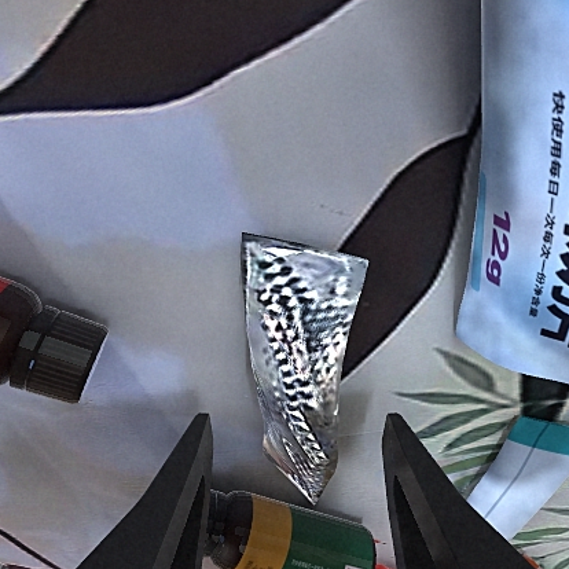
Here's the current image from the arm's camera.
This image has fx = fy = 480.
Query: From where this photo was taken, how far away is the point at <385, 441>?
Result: 12.6 centimetres.
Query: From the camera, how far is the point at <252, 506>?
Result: 15.7 centimetres.
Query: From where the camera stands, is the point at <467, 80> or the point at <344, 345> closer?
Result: The point at <467, 80>.
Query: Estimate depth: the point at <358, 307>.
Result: 12.1 centimetres.
